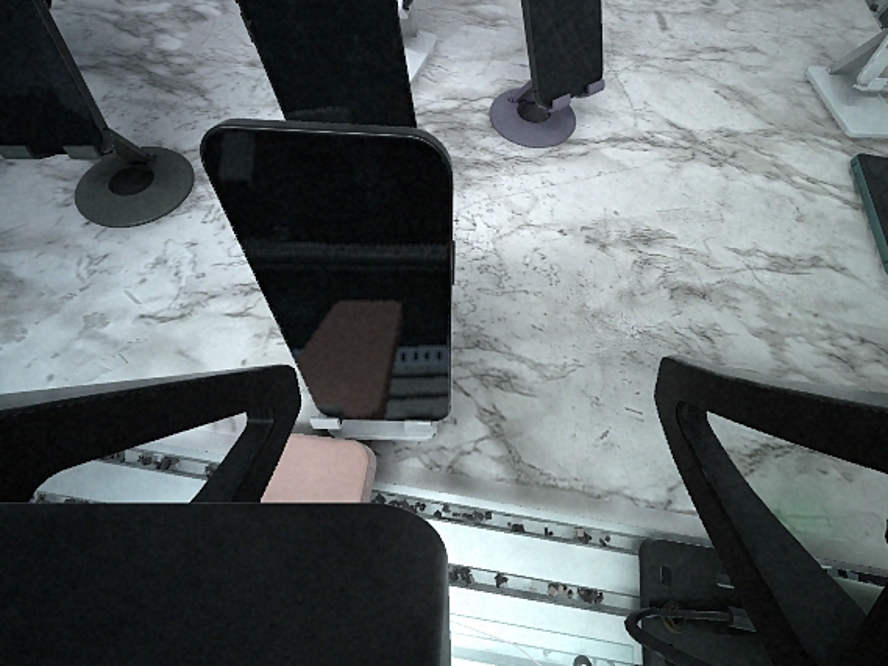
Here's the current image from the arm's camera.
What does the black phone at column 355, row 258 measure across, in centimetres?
About 7.2 cm.

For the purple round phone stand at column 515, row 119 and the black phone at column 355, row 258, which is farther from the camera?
That would be the purple round phone stand.

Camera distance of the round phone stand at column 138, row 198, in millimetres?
It's roughly 277 mm from the lens.

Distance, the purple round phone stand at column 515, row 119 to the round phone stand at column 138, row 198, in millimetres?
Somewhere around 321 mm.

